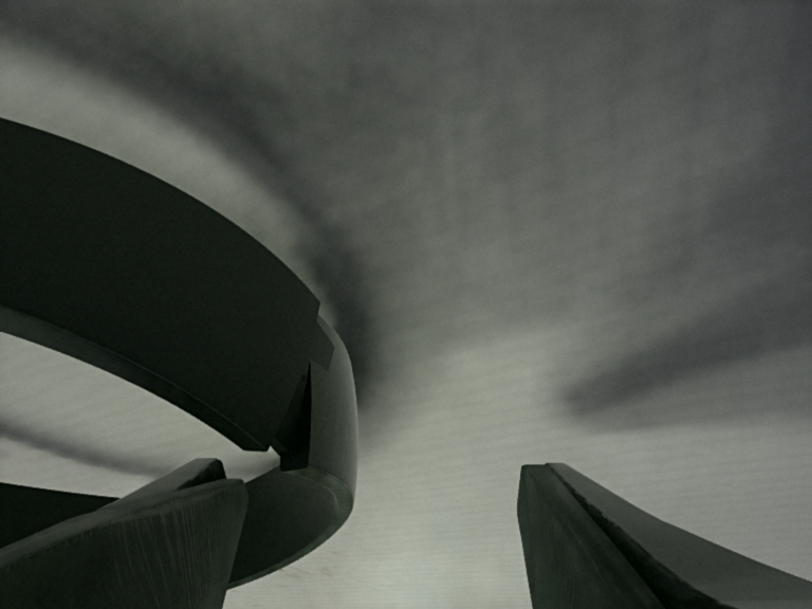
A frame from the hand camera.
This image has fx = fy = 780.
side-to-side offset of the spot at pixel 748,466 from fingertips Right 71 millimetres
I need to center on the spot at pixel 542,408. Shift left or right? Right
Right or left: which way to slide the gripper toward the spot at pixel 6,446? Left
